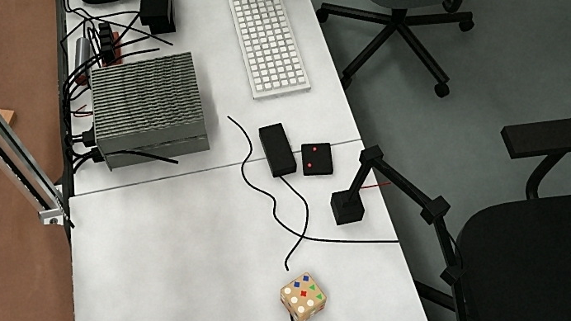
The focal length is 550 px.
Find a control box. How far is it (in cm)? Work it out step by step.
Position in the image: (146, 112)
Opposite edges: (121, 64), (140, 163)
Apparent span = sqrt((140 - 121)^2 + (163 - 64)^2) = 101 px
Actual span: about 20.5 cm
Distance from the camera = focal length * actual span / apparent span = 550 * 20.5 / 101 = 111.6 cm
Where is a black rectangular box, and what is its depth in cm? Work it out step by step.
Position in the image: (279, 158)
Opposite edges: (269, 125), (286, 174)
Apparent span = sqrt((286 - 269)^2 + (174 - 125)^2) = 52 px
Actual span: about 11.2 cm
Distance from the camera = focal length * actual span / apparent span = 550 * 11.2 / 52 = 118.5 cm
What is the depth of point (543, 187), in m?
1.89
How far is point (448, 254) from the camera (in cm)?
77.3
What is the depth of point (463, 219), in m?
1.84
